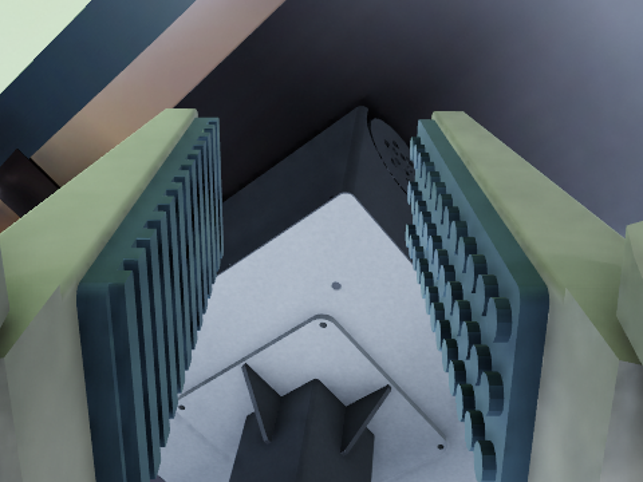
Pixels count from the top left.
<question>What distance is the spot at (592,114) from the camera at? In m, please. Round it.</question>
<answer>1.04 m</answer>
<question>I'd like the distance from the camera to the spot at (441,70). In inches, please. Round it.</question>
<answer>40 in</answer>
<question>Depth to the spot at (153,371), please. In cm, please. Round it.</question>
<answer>6 cm</answer>
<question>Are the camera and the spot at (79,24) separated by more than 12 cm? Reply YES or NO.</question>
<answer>YES</answer>
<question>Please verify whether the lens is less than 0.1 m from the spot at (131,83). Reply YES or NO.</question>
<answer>NO</answer>
